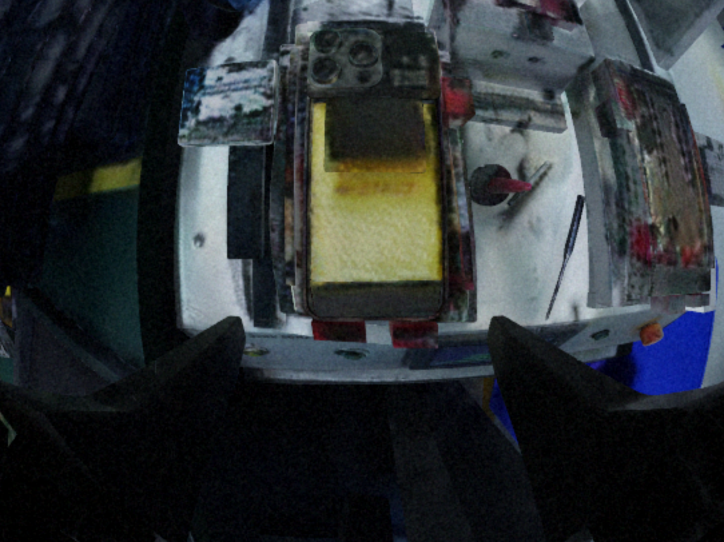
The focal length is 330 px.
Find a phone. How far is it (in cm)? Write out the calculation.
Location: (369, 151)
Edge pixels: (303, 174), (444, 174)
Size in the image = 444 - 303 = 141 px
Real size ≈ 6.9 cm
Depth = focal length × real size / size in the image = 330 × 6.9 / 141 = 16.1 cm
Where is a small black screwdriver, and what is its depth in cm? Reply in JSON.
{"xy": [573, 235], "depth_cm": 23.6}
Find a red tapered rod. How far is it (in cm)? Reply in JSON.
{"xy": [496, 184], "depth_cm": 21.3}
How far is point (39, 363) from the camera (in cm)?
18.6
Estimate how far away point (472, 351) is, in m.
0.276
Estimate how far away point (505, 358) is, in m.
0.089
